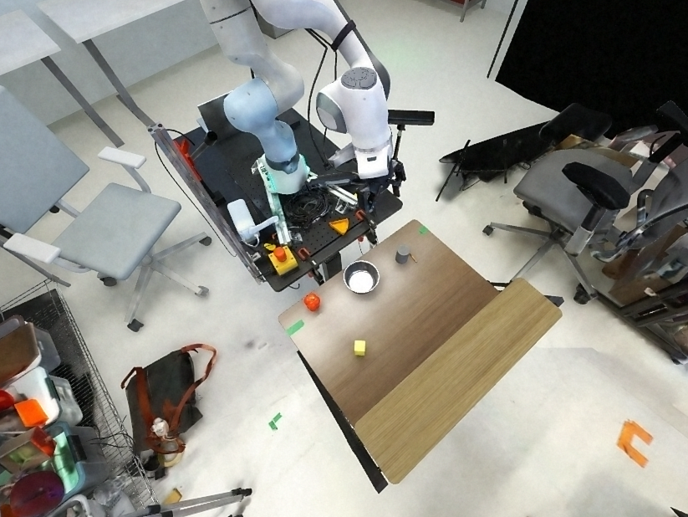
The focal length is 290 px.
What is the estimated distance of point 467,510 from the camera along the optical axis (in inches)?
48.65

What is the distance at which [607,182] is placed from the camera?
1087mm

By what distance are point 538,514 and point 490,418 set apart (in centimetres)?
37.6

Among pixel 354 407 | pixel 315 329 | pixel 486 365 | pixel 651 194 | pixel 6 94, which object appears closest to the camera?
pixel 486 365

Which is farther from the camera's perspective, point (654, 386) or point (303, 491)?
point (654, 386)

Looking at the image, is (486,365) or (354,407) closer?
(486,365)

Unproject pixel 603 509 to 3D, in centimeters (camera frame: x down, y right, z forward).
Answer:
(106.0, 109.7, 122.3)

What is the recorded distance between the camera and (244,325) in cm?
167.4

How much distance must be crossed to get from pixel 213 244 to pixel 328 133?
1.29m

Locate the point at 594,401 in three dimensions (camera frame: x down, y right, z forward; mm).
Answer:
(697, 1221, 1422)

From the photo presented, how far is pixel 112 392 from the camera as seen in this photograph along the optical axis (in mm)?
1520

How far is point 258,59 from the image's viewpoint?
768mm

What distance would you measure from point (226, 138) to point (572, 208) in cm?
165.9

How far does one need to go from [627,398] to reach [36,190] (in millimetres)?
2948

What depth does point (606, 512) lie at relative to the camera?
47.93 inches

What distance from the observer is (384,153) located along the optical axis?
63.9 cm

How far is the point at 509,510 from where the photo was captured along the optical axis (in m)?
1.23
